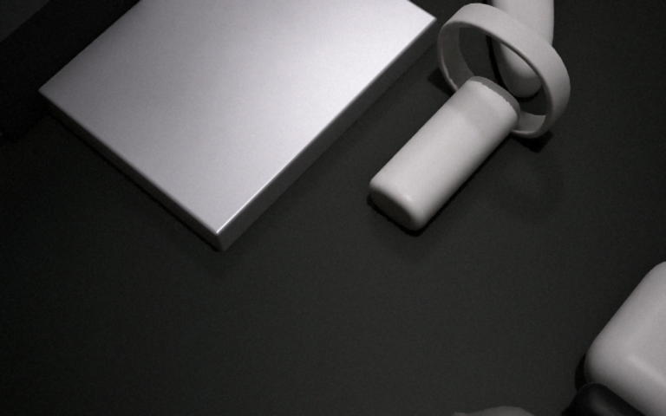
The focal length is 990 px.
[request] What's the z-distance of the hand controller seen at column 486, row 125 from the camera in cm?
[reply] Roughly 60.6 centimeters
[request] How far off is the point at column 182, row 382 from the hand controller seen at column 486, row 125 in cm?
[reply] Roughly 23.9 centimeters
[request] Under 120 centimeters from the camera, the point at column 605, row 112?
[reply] Yes
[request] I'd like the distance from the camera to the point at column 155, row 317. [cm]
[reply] Roughly 59.2 centimeters
